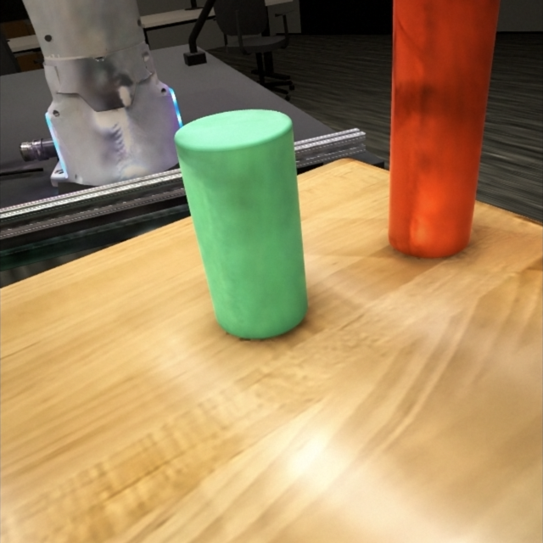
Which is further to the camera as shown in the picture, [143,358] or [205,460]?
[143,358]

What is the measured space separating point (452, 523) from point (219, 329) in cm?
10.4

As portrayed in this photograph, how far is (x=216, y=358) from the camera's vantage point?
0.177 m

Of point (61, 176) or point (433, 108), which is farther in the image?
point (61, 176)

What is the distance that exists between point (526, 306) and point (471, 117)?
0.074 metres

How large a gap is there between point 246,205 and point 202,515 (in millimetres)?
88

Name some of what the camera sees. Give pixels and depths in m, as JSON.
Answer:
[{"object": "green cylinder block", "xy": [236, 195], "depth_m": 0.150}, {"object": "red cylinder block", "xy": [425, 131], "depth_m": 0.185}]

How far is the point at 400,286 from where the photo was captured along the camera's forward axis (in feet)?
0.662

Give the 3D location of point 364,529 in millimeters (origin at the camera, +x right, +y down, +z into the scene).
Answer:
(23, 63, 120)

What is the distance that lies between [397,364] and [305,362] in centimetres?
3.1

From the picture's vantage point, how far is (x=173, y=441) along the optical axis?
0.148m

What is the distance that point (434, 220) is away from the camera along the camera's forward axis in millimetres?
205

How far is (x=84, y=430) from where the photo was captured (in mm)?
156

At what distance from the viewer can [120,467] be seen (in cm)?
14.2

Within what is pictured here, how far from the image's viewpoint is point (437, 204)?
0.201 meters

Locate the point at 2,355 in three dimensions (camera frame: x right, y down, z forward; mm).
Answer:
(-105, 33, 191)

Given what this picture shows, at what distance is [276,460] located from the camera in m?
0.139
